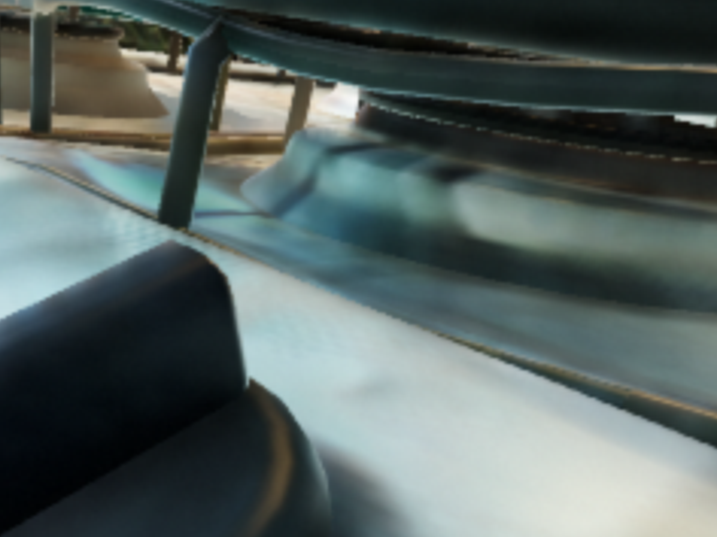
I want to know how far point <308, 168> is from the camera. about 22.4 cm
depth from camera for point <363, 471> about 10.3 cm
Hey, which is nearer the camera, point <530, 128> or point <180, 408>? point <180, 408>
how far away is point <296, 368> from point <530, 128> about 10.0 cm
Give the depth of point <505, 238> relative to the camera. about 19.6 cm
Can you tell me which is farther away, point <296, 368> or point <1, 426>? point <296, 368>
